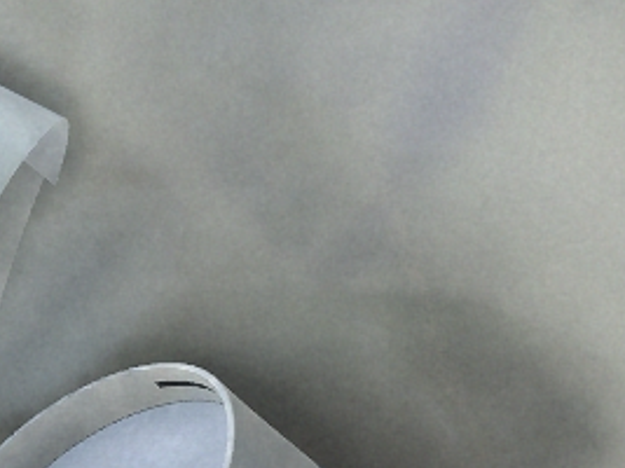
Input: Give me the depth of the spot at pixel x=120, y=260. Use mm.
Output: 193
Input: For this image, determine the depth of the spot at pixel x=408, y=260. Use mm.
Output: 206
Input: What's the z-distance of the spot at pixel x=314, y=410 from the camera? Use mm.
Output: 220
